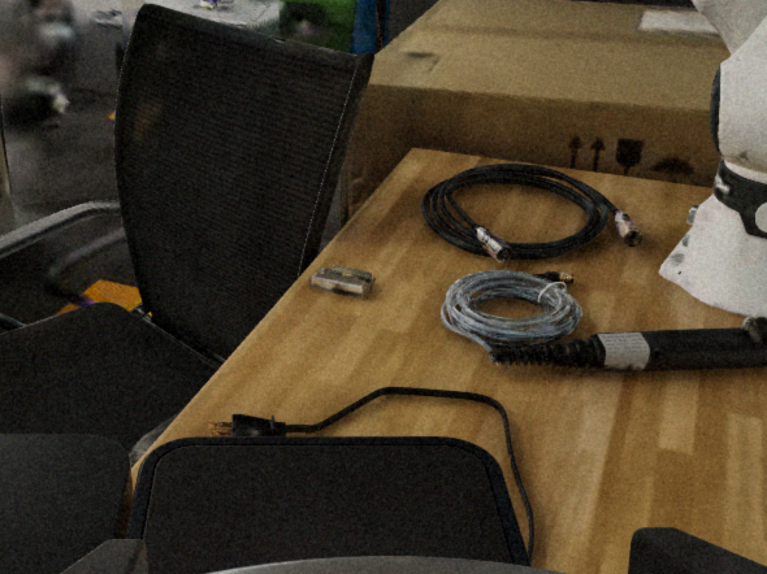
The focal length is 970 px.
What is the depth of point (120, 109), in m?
1.45
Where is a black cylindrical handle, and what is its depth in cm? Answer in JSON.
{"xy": [718, 343], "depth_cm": 91.1}
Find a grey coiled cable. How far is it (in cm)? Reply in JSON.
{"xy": [518, 291], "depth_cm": 103.4}
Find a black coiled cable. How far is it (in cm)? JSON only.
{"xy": [476, 239], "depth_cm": 115.8}
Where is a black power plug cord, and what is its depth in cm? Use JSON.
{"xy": [237, 426], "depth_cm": 81.4}
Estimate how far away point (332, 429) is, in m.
0.85
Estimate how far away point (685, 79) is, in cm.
141.5
